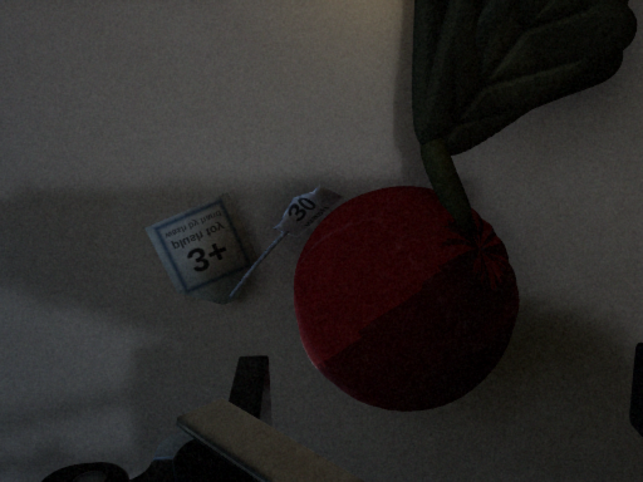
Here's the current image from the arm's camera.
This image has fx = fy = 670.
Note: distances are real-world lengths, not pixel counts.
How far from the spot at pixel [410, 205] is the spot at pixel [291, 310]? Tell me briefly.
8.0 cm

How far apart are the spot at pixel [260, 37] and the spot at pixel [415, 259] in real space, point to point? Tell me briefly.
~10.4 cm

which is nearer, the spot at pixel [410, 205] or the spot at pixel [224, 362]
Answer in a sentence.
The nearer one is the spot at pixel [410, 205].

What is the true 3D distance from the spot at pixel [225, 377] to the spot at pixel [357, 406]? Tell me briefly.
roughly 5.7 cm

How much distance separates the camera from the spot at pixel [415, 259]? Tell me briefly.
Around 20.2 cm.

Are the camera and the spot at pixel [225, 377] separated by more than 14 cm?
yes

